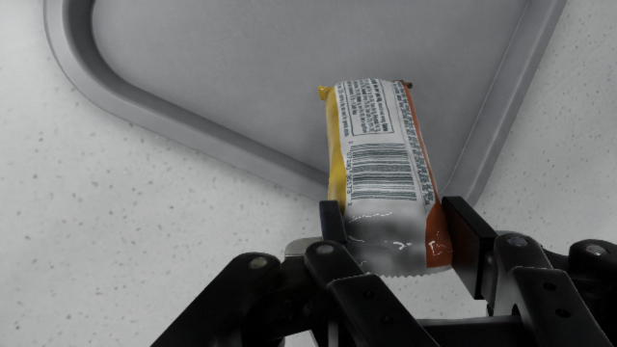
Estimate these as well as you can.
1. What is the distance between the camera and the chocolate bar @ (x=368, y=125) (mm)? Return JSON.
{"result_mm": 192}
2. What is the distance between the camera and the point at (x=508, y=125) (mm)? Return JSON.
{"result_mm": 327}
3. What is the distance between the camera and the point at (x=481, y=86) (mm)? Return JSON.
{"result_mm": 334}
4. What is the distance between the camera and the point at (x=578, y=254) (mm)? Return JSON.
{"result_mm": 117}
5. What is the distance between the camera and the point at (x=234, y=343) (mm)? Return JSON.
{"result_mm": 98}
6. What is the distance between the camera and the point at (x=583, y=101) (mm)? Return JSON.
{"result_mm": 371}
